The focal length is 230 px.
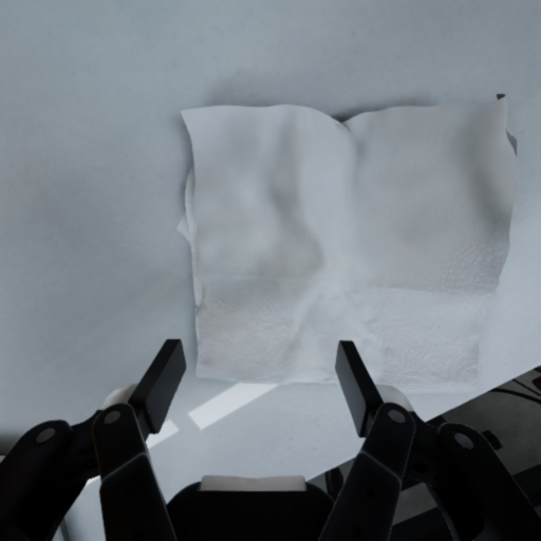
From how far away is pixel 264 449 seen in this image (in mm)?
222

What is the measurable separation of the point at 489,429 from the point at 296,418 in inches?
62.03

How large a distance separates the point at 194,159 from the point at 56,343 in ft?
0.69

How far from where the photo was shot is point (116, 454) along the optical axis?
0.07 metres

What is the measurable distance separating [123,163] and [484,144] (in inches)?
9.29

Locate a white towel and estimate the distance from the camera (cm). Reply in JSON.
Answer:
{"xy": [287, 183], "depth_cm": 14.9}

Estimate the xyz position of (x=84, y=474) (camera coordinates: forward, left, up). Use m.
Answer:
(0.079, 0.064, -0.070)

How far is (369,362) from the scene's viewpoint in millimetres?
181

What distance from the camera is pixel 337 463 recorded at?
220mm

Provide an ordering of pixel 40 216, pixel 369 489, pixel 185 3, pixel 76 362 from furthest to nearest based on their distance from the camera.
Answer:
pixel 76 362 → pixel 40 216 → pixel 185 3 → pixel 369 489

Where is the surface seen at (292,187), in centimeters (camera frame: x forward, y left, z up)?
(14.8, -1.4, 5.3)

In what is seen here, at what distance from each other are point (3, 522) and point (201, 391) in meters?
0.16

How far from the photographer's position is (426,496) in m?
1.25

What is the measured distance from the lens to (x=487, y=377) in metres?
0.20

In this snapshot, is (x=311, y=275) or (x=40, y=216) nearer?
(x=311, y=275)

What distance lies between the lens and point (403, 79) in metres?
0.16

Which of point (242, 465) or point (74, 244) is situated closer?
point (74, 244)

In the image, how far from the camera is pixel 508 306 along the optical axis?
18.4 cm
